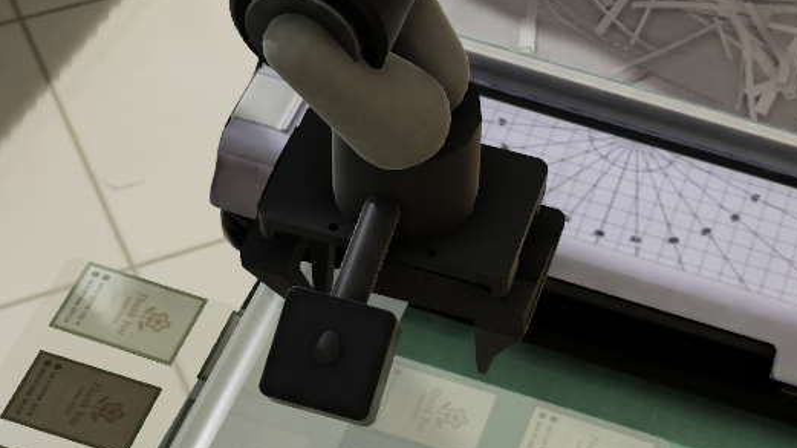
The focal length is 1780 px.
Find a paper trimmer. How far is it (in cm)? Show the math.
Location: (745, 249)
Endpoints: (687, 392), (747, 117)
Apparent size = √((747 − 687)² + (392 − 117)²) = 281 px
True size ≈ 14.0 cm
Depth = focal length × true size ÷ apparent size = 1780 × 14.0 ÷ 281 = 88.7 cm
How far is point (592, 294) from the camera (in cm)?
85.9
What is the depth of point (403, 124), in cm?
63.4
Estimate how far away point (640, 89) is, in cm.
89.4
